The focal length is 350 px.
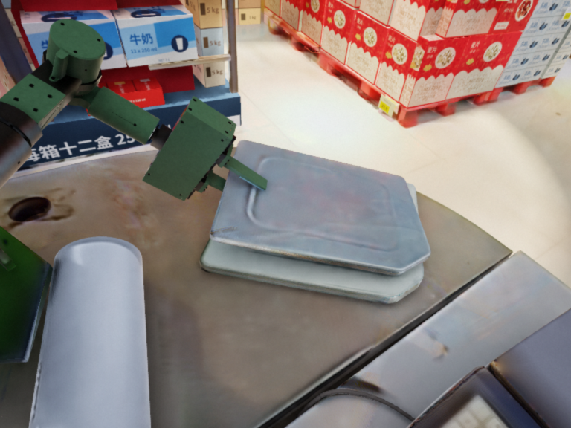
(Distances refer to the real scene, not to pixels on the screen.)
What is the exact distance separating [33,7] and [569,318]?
2080 mm

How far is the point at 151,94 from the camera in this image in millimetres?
1965

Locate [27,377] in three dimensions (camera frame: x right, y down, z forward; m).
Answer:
(-0.306, 0.195, 0.450)

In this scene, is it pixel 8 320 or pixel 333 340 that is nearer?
pixel 8 320

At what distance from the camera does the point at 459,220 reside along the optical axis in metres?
0.685

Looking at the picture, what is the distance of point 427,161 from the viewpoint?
2.172 metres

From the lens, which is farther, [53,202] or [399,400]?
[53,202]

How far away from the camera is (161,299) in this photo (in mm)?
532

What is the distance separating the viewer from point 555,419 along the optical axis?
0.312 meters

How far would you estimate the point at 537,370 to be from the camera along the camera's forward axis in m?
0.344

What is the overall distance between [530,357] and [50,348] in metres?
0.496

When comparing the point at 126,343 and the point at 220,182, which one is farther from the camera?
the point at 220,182

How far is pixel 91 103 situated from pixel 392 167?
6.105 feet

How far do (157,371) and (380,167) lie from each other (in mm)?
1857

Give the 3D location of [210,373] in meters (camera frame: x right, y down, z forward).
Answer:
(-0.094, 0.203, 0.460)

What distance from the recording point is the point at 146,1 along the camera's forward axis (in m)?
1.875

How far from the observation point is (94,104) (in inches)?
19.05

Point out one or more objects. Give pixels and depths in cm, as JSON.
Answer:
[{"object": "steel weighing pan", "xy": [280, 218], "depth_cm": 54.9}]
